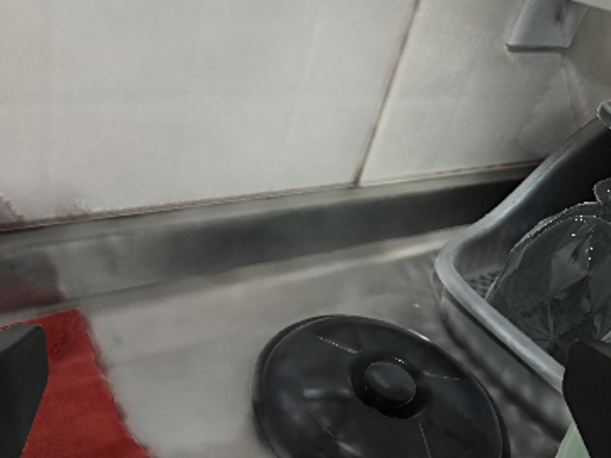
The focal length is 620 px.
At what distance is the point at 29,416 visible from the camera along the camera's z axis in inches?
3.69

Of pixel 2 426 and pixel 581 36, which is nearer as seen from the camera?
pixel 2 426

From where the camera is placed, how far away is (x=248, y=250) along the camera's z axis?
15.42 inches

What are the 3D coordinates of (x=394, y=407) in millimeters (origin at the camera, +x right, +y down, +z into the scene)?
(47, 95, 334)

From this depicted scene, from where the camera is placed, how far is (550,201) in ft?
1.627

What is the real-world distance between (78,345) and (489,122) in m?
0.343

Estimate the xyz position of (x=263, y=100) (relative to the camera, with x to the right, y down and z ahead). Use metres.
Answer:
(-0.024, -0.073, 0.357)

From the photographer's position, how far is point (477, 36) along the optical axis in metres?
0.428

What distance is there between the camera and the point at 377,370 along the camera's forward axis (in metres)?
0.341

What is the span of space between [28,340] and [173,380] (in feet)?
0.809

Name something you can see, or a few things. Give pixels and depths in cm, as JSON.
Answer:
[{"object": "upturned goblet", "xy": [576, 270], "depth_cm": 38.2}, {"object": "black round pot lid", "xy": [381, 430], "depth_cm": 31.1}]

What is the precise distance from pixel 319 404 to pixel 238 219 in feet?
0.403

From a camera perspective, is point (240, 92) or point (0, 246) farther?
point (240, 92)

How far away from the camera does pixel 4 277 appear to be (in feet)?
0.999

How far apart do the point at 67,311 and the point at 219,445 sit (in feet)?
0.349

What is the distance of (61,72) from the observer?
0.923 ft

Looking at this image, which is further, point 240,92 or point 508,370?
point 508,370

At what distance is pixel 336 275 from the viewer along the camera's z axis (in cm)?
42.7
